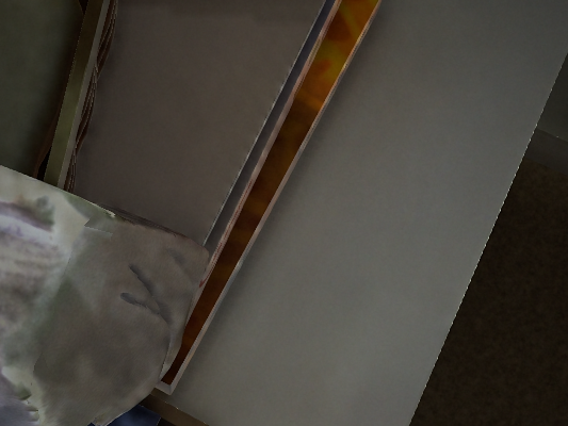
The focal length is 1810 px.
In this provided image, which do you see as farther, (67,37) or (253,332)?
(253,332)

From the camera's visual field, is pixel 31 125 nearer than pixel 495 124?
Yes

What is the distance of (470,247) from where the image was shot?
120.0cm

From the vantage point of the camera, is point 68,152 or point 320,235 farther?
point 320,235

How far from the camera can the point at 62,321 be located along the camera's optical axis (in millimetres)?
947

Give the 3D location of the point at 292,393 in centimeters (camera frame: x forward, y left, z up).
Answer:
(117.1, -0.6, -11.7)

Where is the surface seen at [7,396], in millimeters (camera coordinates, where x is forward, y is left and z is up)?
(940, 143, -95)

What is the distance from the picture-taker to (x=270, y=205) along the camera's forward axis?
3.809ft

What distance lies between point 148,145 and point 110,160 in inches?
0.97

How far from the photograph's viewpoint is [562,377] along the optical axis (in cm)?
228.0

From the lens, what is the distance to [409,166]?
3.973 feet

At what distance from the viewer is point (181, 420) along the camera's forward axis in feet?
3.647

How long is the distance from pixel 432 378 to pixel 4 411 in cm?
135.4

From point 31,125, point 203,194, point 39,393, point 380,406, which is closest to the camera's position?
point 39,393

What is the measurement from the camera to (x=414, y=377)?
117.8 cm

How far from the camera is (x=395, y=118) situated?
3.996ft

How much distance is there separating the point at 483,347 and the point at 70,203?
1.404 metres

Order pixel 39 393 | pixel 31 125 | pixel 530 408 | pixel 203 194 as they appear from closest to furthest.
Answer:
pixel 39 393 → pixel 31 125 → pixel 203 194 → pixel 530 408

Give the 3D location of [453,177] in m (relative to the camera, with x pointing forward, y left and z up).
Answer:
(1.211, -0.113, 0.024)

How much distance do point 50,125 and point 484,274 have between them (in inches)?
52.81

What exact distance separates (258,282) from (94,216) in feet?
0.843

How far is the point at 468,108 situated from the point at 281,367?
0.218m

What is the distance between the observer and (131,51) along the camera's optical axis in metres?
1.100
